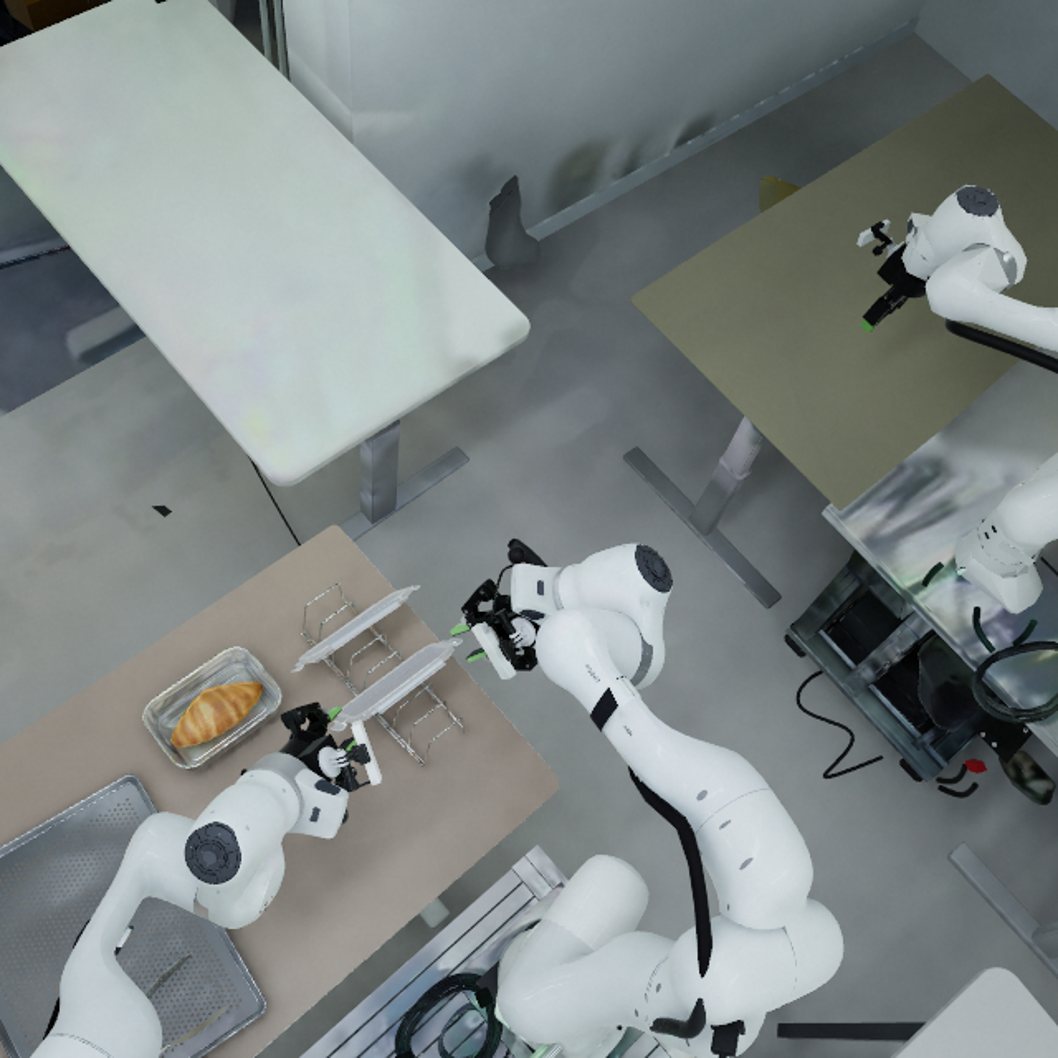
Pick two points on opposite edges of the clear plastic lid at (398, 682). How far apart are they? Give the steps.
Actual size: about 23.1 cm
Edge pixels: (334, 730), (457, 639)
Size in pixels = sqrt((457 - 334)^2 + (730 - 639)^2) = 153 px
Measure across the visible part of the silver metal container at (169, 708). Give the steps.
Actual size: about 18.9 cm
Edge pixels: (160, 746), (266, 669)
Size in pixels = sqrt((266 - 160)^2 + (746 - 669)^2) = 131 px
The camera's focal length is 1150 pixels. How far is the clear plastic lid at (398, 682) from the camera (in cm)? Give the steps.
Depth = focal length * actual size / size in pixels = 1150 * 23.1 / 153 = 173.6 cm
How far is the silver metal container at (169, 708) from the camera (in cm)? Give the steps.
Depth = focal length * actual size / size in pixels = 1150 * 18.9 / 131 = 165.9 cm
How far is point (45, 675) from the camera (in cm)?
262.5
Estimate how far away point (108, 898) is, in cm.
130.1
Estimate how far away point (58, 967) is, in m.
1.609
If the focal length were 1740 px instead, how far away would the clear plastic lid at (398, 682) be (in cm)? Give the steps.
Depth = focal length * actual size / size in pixels = 1740 * 23.1 / 153 = 262.7 cm
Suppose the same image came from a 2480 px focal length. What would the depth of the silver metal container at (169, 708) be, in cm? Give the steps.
Depth = focal length * actual size / size in pixels = 2480 * 18.9 / 131 = 357.8 cm
